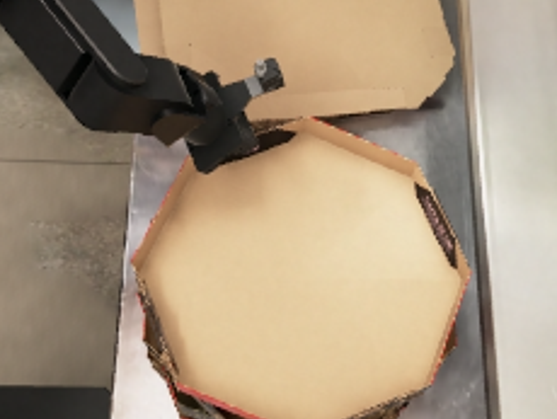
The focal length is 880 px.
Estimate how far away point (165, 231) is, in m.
1.02
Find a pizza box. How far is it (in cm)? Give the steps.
Position in the image: (296, 226)
Edges: (155, 216), (447, 338)
Size in the image = √((447 - 155)² + (338 - 216)²) = 316 px
Actual size ≈ 36.6 cm
Depth = focal length × actual size / size in the image = 880 × 36.6 / 316 = 101.9 cm
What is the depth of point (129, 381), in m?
1.13
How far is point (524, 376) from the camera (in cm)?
102.2
